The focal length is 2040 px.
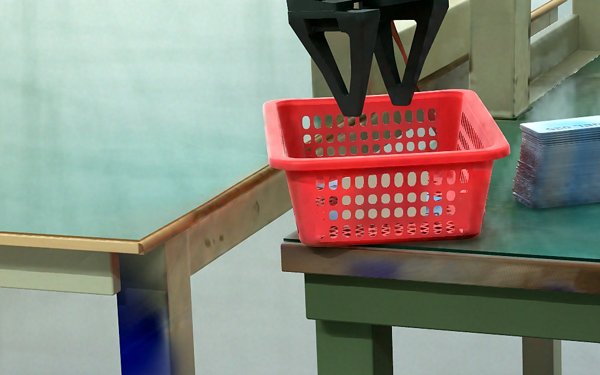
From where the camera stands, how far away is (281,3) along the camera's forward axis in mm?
2455

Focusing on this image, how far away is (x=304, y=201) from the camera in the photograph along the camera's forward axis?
1.319 meters

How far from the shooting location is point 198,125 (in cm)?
176.2

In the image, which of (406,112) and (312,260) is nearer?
(312,260)

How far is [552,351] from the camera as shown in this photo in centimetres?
249.1

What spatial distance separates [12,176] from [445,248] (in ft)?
1.384

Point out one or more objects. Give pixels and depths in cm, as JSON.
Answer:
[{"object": "small red basket", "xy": [467, 133], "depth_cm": 145.3}]

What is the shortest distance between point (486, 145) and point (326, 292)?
0.144 m

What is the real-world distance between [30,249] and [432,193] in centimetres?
31.0

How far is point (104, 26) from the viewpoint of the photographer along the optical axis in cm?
233.8

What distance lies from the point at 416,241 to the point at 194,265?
0.690ft

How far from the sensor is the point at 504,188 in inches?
58.04

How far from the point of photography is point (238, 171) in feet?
5.185

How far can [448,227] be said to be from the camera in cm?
136.3

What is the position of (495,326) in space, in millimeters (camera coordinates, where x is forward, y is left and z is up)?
(1325, -127, -90)

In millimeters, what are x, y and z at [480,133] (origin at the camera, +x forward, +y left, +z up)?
(1391, -123, 37)

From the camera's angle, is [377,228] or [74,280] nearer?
[377,228]

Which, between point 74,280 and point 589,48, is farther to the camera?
point 589,48
